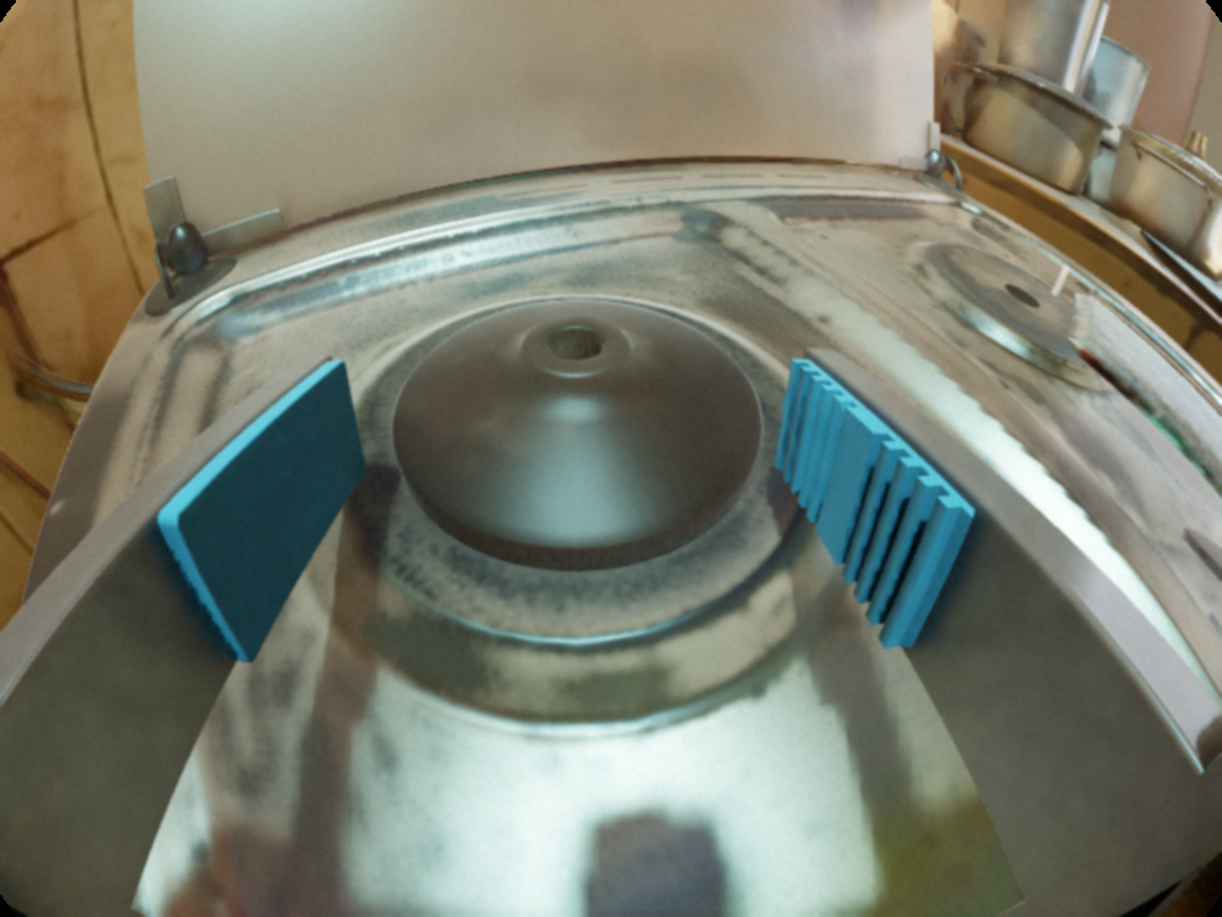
**I need the actual distance from the steel pot at pixel x=1127, y=198 to the dark burner cap at pixel x=546, y=419, not the on-screen one. Answer in centimeters. A rough figure will do. Return JSON.**
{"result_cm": 64}

**How wide is the dark burner cap at pixel x=546, y=419, so I know how far to open the claw? Answer in centimeters. A rough figure will do. Return JSON.**
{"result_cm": 7}

**which is deeper the steel pot at pixel x=1127, y=198 or the dark burner cap at pixel x=546, y=419
Return JSON.**
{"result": "steel pot"}

